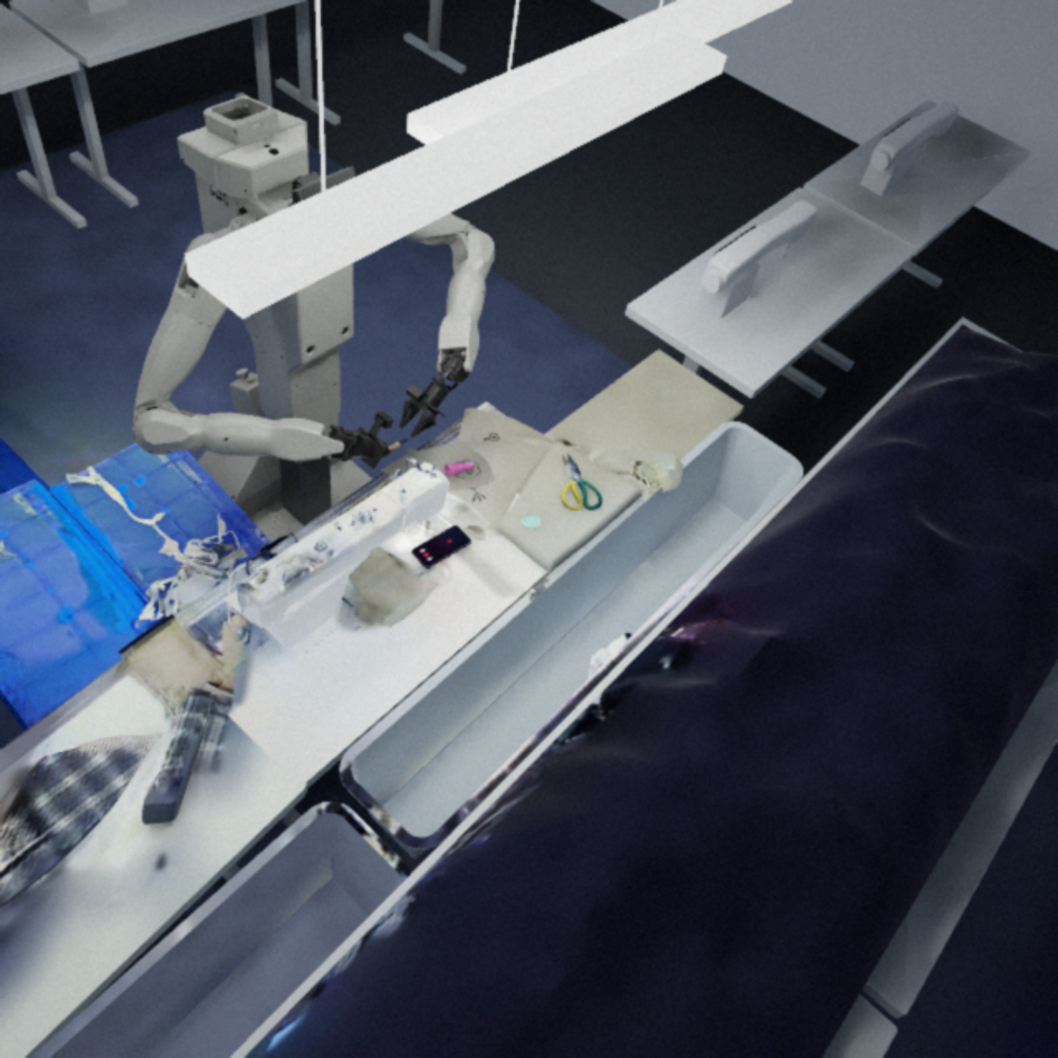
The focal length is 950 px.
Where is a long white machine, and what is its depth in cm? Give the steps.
Position in the image: (303, 604)
Opposite edges: (254, 622), (447, 477)
Size in pixels = √((447 − 254)² + (622 − 477)²) = 241 px
Actual size ≈ 60.5 cm
Depth = focal length × actual size / size in pixels = 950 × 60.5 / 241 = 238.5 cm
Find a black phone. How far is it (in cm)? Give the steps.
Position in the image: (445, 541)
Opposite edges: (417, 560), (464, 533)
Size in pixels = √((464 − 417)² + (560 − 533)²) = 54 px
Actual size ≈ 15.6 cm
Depth = focal length × actual size / size in pixels = 950 × 15.6 / 54 = 274.4 cm
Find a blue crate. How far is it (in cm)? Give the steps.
Position in the image: (172, 478)
Opposite edges: (157, 527), (211, 477)
Size in pixels = √((211 − 157)² + (527 − 477)²) = 74 px
Actual size ≈ 23.0 cm
Depth = focal length × actual size / size in pixels = 950 × 23.0 / 74 = 295.3 cm
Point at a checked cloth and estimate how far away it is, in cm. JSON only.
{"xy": [30, 809], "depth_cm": 202.8}
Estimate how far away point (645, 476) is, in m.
2.844
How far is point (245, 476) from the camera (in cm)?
308.2
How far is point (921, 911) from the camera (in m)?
2.174
